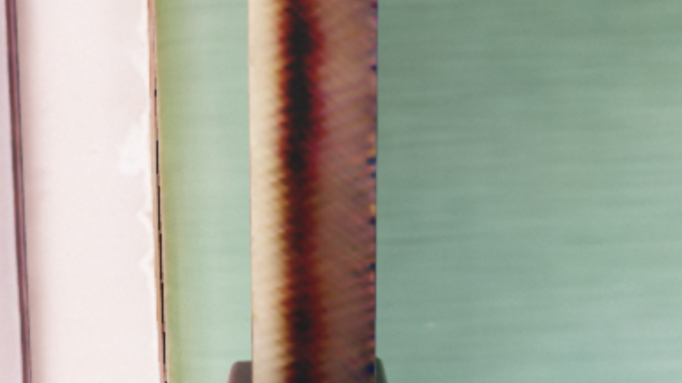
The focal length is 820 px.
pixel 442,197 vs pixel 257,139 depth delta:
0.354 m.
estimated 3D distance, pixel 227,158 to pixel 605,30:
0.227 m.
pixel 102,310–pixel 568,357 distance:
0.293 m.
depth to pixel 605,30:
0.477 m.
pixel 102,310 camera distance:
0.521 m.
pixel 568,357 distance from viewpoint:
0.486 m.
